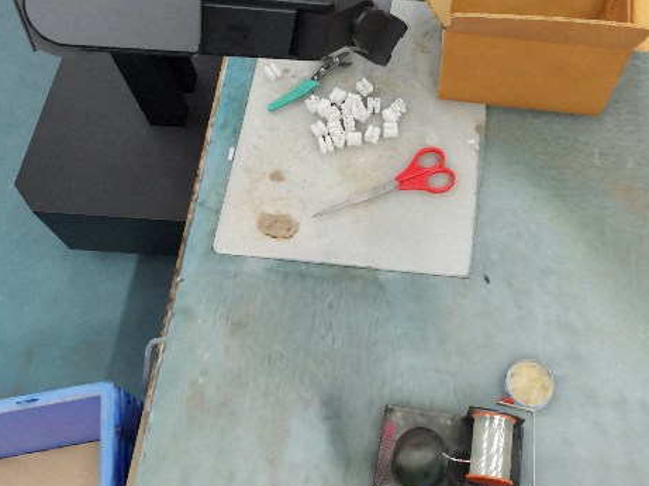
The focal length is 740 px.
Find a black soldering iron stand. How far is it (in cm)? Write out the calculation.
Location: (411, 444)
Edge pixels: (375, 468), (520, 468)
Size in pixels = 520 − 375 = 145 px
Physical size ≈ 15.7 cm
Depth = focal length × physical size / size in pixels = 740 × 15.7 / 145 = 80.1 cm
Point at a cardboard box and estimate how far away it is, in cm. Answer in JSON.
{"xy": [563, 27], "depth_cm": 85.8}
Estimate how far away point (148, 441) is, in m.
0.834
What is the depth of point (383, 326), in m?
0.896
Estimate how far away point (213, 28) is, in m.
0.798
